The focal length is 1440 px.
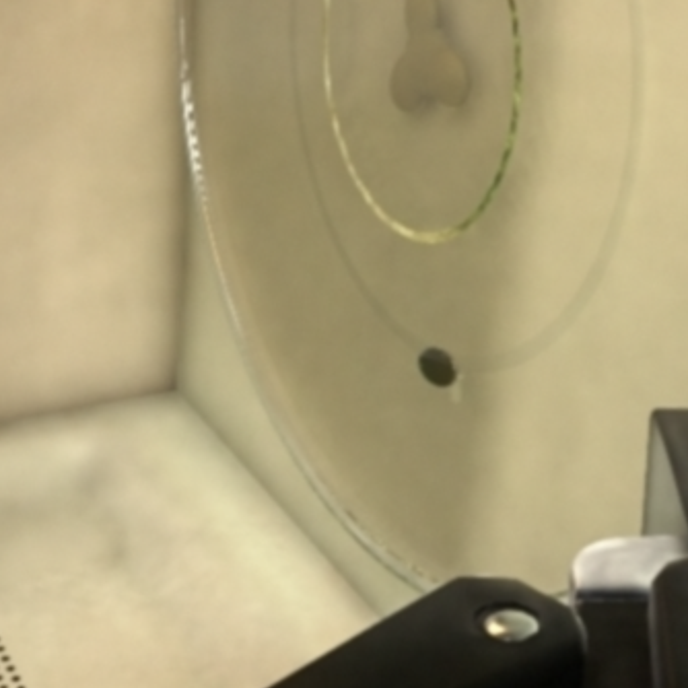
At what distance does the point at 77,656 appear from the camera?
0.399m

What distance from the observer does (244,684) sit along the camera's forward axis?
389 mm

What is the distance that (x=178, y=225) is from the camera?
483mm

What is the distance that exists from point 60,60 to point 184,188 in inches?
2.44

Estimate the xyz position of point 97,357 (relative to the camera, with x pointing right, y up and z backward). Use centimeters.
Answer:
(-8.2, -0.4, -49.0)

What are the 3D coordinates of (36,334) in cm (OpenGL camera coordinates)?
(-9.9, 0.3, -47.5)

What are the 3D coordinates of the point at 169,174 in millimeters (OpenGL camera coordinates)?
(-57, 56, -473)

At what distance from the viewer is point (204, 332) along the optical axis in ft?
1.577

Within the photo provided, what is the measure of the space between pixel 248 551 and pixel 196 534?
1.8cm

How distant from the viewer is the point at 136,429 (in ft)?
1.591

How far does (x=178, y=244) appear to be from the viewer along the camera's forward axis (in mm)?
486

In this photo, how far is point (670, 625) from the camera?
114 millimetres

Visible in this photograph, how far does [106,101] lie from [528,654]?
1.196ft

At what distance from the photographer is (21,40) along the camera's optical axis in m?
0.429

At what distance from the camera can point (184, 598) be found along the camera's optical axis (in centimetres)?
42.0

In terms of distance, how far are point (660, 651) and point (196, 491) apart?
1.149 feet
